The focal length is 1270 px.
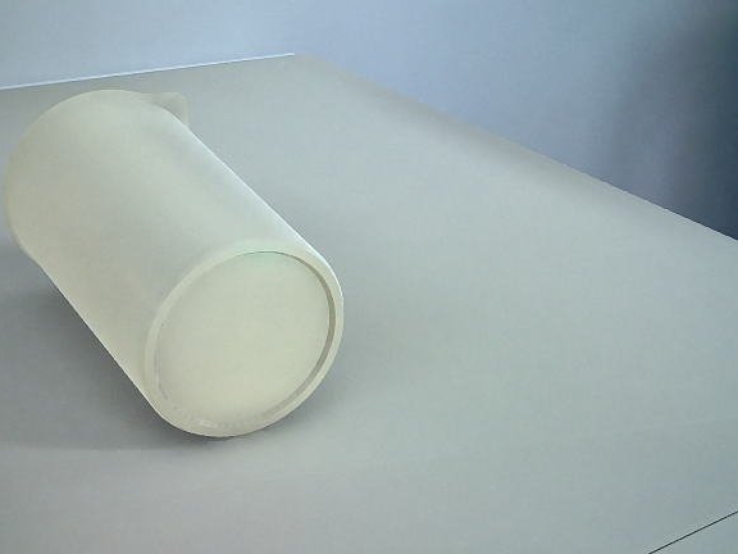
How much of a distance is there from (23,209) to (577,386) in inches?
6.70

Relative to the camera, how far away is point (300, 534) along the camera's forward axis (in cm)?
29.8

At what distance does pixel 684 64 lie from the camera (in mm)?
913

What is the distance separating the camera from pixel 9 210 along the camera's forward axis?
38.9cm

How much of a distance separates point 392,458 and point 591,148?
0.592m

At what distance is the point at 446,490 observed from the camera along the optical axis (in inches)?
12.49

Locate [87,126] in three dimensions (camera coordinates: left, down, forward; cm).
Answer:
(8.2, -4.4, 37.3)

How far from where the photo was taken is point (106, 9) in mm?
633

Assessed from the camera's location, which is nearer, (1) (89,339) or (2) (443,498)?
(2) (443,498)

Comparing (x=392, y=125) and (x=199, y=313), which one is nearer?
(x=199, y=313)

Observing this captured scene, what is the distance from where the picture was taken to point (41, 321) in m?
0.388

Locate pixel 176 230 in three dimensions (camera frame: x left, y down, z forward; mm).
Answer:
(48, -12, 318)

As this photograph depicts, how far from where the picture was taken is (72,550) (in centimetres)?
28.7

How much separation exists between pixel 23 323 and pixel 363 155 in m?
0.200

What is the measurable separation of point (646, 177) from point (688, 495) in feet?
2.096

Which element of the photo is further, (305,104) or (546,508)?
(305,104)

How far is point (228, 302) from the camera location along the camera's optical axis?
0.316 m

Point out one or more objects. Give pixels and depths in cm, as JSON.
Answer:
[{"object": "off-white cup", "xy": [164, 226], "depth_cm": 32.1}]
